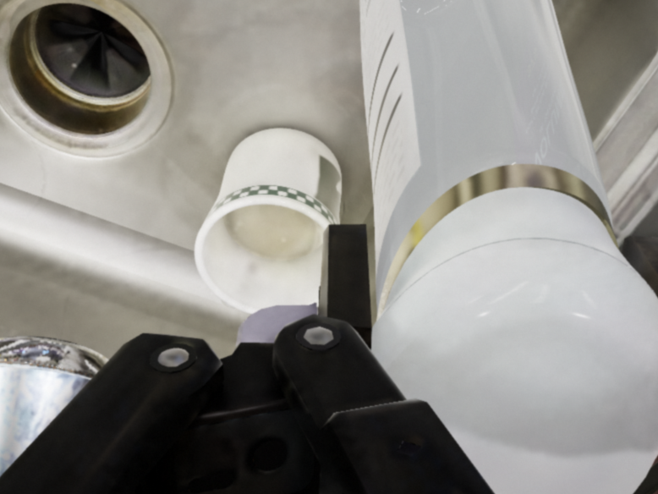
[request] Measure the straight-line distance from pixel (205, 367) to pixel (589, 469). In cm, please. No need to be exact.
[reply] 7
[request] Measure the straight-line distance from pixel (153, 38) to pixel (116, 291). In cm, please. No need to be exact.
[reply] 17
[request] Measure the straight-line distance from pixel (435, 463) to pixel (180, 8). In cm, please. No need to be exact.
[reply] 46
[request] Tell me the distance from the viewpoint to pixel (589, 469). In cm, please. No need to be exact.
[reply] 14
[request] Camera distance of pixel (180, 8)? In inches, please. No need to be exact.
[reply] 20
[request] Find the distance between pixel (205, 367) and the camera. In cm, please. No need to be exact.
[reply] 11
